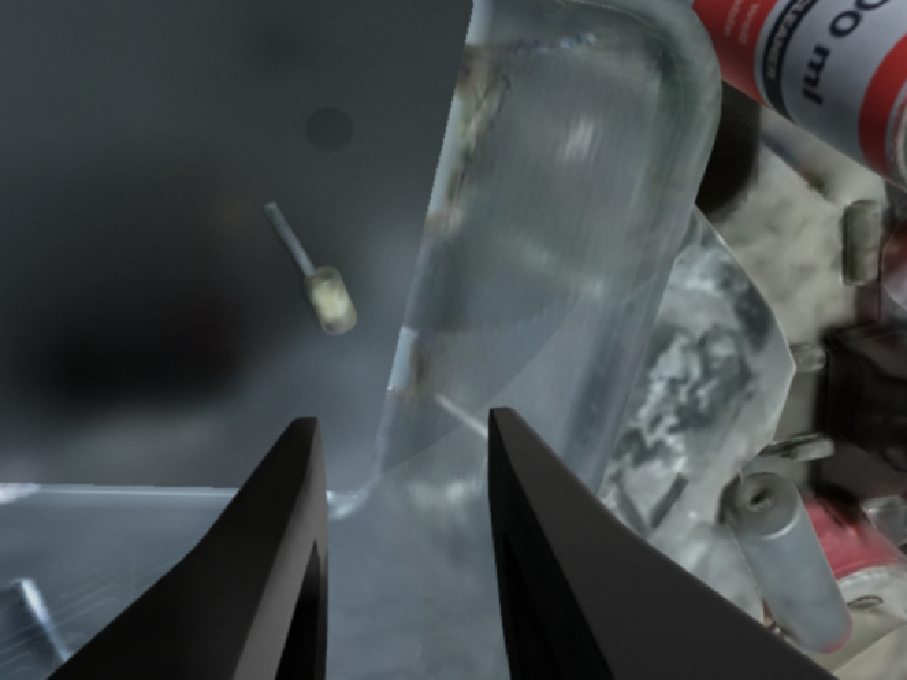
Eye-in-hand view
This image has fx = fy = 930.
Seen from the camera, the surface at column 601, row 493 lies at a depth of 310 mm.
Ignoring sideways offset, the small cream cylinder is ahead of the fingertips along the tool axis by 76 mm.
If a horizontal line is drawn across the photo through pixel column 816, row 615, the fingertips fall above it.
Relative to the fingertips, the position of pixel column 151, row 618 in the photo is lower.
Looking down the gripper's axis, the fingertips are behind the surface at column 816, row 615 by 140 mm.
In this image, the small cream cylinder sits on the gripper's left.
